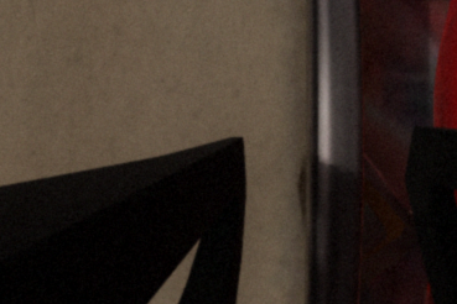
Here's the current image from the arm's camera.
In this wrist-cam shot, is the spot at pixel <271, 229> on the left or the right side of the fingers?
left
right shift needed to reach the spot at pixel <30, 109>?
nope
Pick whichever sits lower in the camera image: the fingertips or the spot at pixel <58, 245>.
the spot at pixel <58, 245>
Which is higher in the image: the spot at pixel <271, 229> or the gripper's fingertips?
the gripper's fingertips
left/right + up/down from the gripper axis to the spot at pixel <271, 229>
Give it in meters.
0.014 m left, 0.037 m down
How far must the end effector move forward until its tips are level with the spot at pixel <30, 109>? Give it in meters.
0.053 m
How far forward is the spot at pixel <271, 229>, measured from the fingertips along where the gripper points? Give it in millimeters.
20 mm
